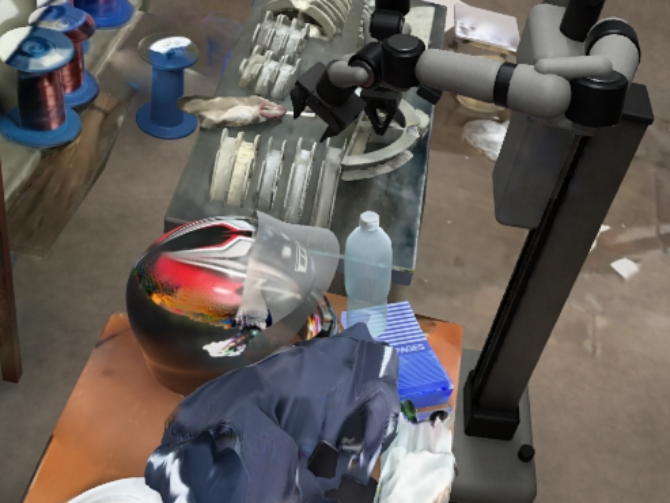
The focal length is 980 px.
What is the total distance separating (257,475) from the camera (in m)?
1.462

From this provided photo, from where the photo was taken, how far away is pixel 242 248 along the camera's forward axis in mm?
1563

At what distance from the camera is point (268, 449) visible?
146.2 centimetres

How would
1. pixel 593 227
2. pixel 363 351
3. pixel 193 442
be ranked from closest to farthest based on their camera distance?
pixel 193 442
pixel 363 351
pixel 593 227

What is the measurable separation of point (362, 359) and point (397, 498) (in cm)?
22.9

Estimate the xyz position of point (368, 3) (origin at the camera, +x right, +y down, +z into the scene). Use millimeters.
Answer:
(83, -594, 2388)

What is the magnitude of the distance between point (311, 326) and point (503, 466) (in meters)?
0.887

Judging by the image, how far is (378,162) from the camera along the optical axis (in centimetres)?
178.6

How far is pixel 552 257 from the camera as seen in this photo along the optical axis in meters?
2.038

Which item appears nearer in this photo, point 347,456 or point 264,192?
point 347,456

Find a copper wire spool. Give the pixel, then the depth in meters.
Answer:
[50, 120], 3.165 meters

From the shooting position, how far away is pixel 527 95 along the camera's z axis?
4.429 ft

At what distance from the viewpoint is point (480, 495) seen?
93.38 inches

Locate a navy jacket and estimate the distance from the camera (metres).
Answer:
(226, 465), 1.466 metres

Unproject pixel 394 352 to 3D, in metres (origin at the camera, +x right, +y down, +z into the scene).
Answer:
(0.098, 0.168, 1.619)

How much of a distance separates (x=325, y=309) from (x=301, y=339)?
0.111m

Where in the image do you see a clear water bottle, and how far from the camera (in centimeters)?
(368, 309), 174.4 centimeters

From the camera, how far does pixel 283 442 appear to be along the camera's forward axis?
57.63 inches

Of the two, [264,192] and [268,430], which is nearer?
[268,430]

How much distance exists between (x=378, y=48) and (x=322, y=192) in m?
0.389
